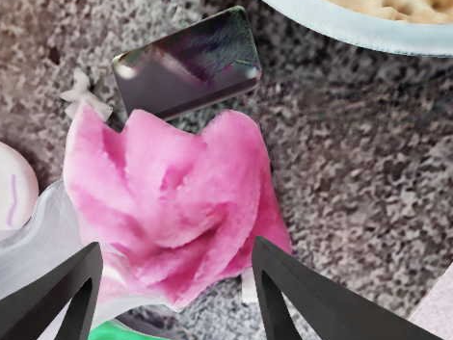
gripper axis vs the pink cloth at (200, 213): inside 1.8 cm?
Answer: No
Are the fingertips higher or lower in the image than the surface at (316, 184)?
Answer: Lower
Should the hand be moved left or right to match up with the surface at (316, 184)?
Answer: Right
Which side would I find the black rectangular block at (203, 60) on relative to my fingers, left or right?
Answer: Right
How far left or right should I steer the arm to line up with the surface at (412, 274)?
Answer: 19.6 cm right
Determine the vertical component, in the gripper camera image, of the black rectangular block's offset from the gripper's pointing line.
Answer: 6.5 cm up
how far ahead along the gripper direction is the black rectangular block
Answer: 13.0 cm
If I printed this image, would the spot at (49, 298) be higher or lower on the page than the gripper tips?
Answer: Lower
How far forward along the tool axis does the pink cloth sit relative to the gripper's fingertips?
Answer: 7.8 cm
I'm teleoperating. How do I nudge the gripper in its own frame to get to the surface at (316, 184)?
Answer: 11.7 cm right; 2.8 cm down; 10.6 cm forward
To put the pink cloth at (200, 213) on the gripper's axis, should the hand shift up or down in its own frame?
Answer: Down
